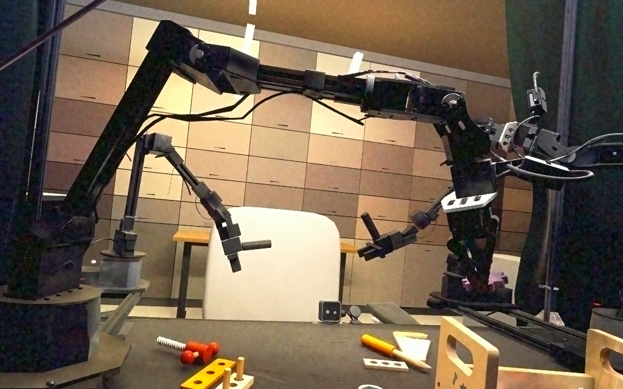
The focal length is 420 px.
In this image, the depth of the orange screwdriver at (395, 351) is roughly 0.731 metres.
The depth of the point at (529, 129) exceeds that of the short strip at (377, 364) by 0.181 metres.
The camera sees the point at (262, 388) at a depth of 0.565 metres.
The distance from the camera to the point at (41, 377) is 0.443 metres.
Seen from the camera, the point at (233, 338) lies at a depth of 0.765 metres.
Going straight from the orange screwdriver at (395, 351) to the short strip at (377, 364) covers 0.065 metres.
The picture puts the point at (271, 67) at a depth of 0.503 metres.
